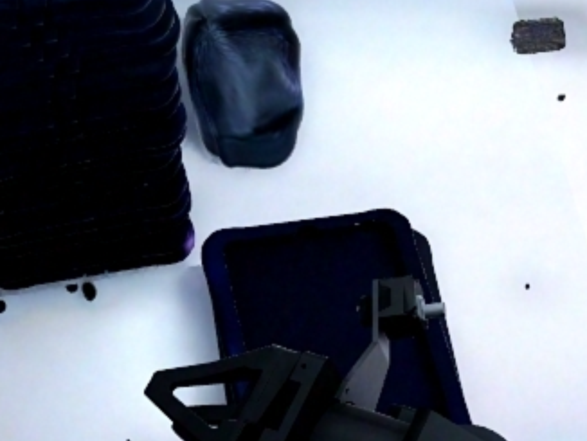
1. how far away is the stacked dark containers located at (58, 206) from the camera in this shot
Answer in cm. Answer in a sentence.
The depth is 102.8 cm.
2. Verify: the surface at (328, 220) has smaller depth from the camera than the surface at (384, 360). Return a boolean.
false
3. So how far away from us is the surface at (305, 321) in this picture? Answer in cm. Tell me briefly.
Maybe 104.7 cm.
